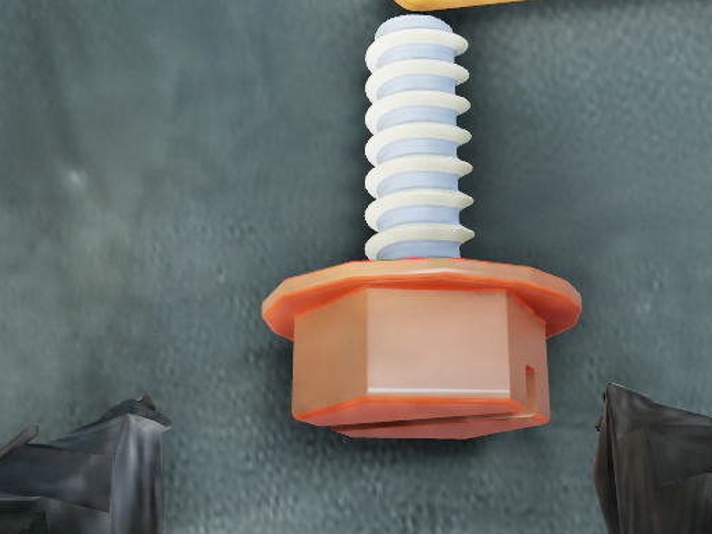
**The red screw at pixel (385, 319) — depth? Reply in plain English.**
Somewhere near 9.7 cm.

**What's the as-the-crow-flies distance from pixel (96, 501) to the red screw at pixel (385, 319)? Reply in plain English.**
Around 3.1 cm, point to point.

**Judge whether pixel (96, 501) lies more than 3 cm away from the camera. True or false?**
true

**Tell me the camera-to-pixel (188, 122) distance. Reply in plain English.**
12.6 cm, roughly.

